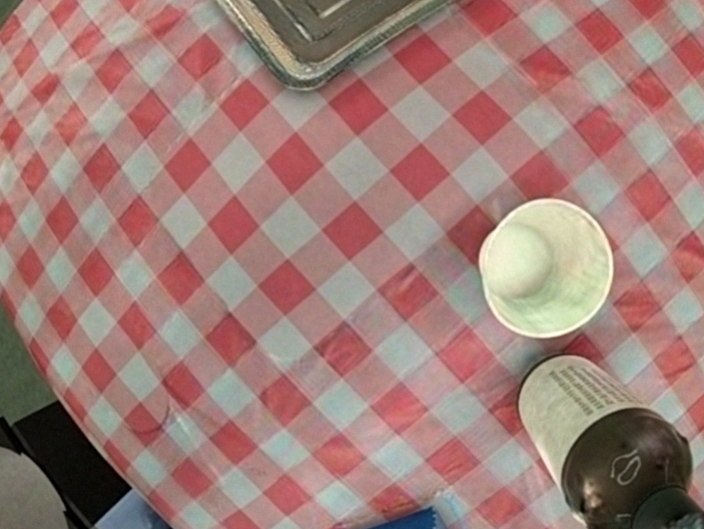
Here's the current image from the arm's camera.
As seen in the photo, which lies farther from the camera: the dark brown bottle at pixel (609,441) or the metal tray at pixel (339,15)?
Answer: The metal tray
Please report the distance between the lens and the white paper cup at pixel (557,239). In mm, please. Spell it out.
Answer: Two hundred seventy-nine millimetres
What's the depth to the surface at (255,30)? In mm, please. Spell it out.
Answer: Three hundred four millimetres
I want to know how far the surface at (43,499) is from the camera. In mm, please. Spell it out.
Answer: Three hundred fifty-six millimetres
